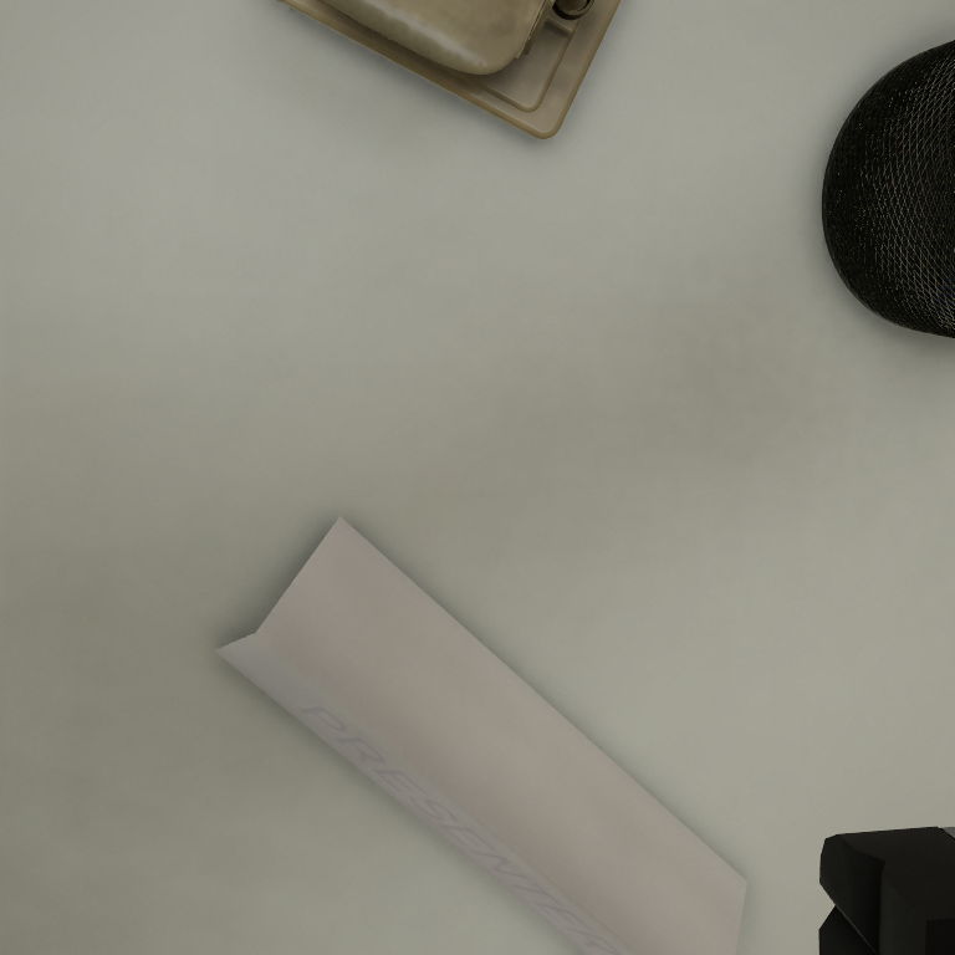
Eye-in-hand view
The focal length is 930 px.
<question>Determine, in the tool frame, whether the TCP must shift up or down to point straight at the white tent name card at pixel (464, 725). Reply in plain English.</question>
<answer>For pointing at the white tent name card at pixel (464, 725), the required vertical shift in the gripper's frame is down.</answer>
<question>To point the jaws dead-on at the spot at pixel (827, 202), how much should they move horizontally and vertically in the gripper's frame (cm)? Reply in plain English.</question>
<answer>Aligning the claw with the spot at pixel (827, 202) in the gripper's own frame takes 12.6 cm to the right and 10.7 cm up.</answer>
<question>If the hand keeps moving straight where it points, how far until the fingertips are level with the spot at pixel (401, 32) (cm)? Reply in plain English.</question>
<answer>For the fingertips to be even with the spot at pixel (401, 32), the arm must advance 15.2 cm.</answer>
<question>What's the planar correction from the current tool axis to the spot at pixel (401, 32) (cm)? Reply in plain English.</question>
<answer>To line the gripper up with the spot at pixel (401, 32) in its own frame, it should move 0.1 cm to the right and 13.6 cm up.</answer>
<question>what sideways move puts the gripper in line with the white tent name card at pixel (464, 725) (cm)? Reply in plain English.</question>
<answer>For the fingers to line up with the white tent name card, the hand should shift 1.9 cm to the right.</answer>
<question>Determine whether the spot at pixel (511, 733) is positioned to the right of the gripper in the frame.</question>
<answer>Yep</answer>
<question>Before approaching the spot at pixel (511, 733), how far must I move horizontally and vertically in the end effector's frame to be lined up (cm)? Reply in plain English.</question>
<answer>Aligning the claw with the spot at pixel (511, 733) in the tool frame takes 3.5 cm to the right and 5.8 cm down.</answer>
